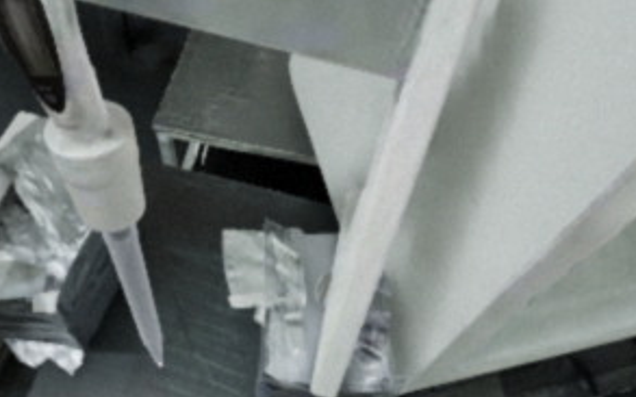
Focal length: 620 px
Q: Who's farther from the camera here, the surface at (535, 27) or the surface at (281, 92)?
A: surface at (281, 92)
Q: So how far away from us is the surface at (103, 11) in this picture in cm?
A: 91.0
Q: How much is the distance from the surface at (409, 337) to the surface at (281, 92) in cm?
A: 33.5
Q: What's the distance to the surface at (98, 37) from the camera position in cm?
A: 88.3
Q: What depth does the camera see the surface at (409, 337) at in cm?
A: 42.1
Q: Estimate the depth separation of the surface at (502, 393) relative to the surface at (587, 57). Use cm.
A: 27.4
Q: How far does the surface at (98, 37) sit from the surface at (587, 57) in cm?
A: 79.6
